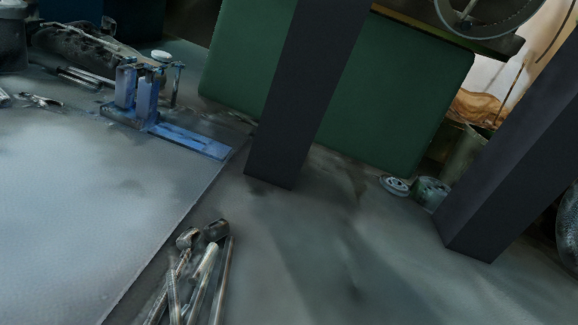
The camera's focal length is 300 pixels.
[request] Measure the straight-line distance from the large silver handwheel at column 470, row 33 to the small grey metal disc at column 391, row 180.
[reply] 493 mm
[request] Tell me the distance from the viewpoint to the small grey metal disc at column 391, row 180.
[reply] 1042 mm
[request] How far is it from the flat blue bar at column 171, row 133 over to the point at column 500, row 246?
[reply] 952 mm
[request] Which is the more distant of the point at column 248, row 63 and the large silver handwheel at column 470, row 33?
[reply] the point at column 248, row 63
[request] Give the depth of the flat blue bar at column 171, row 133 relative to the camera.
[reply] 829 mm
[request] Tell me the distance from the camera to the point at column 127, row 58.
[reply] 761 mm
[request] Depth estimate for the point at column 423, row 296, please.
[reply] 650 mm
